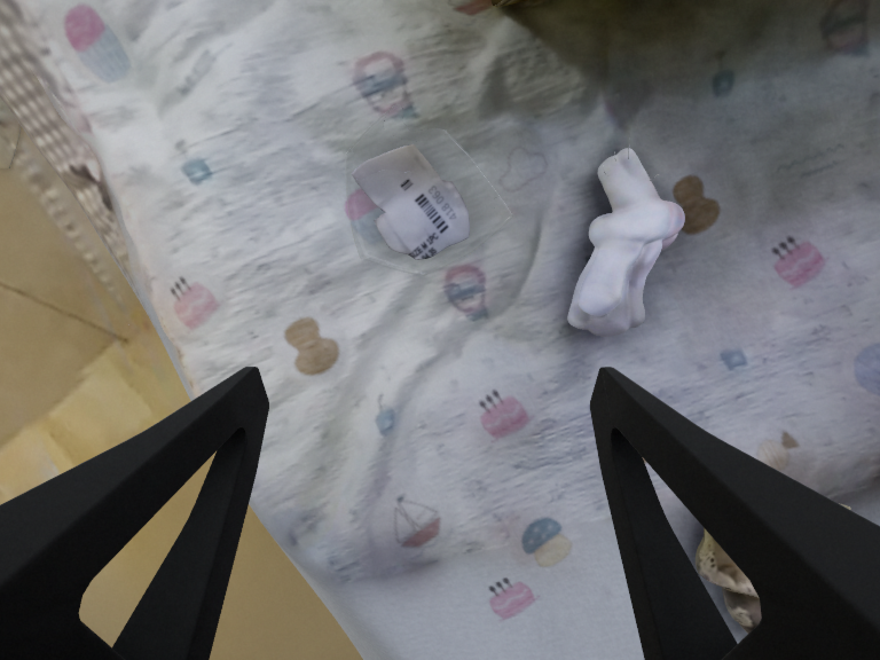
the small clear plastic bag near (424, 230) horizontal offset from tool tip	Left 0.4 cm
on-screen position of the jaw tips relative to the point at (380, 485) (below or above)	Above
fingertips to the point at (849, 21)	25.8 cm
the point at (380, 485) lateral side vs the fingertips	Left
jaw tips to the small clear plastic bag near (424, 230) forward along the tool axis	10.0 cm
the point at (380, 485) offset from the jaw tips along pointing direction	4.2 cm
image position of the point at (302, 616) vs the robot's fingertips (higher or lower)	Lower
